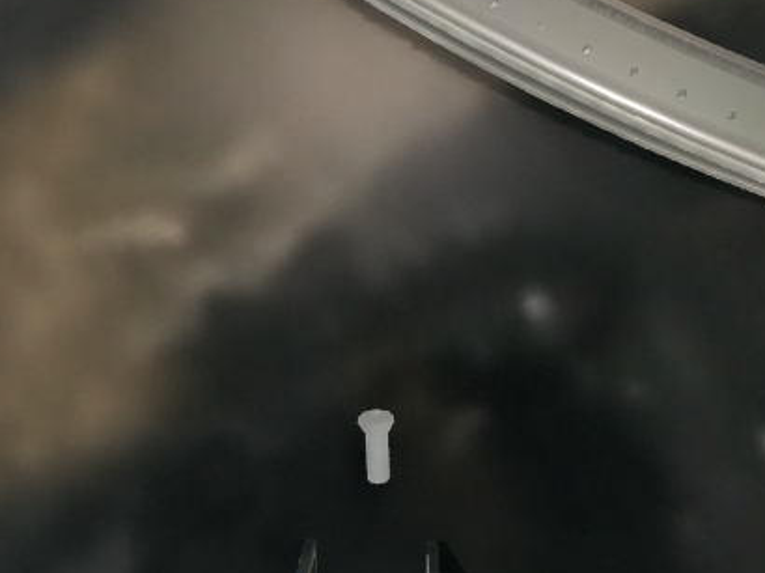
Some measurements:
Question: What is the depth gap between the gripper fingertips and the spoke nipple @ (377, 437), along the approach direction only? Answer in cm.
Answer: approximately 3.1 cm

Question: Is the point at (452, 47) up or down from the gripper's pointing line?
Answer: up

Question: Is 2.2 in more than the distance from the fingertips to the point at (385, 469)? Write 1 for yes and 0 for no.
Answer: 1

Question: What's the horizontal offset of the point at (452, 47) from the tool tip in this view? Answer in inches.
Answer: 0.4 in right

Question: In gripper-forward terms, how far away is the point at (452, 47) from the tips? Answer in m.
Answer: approximately 0.006 m

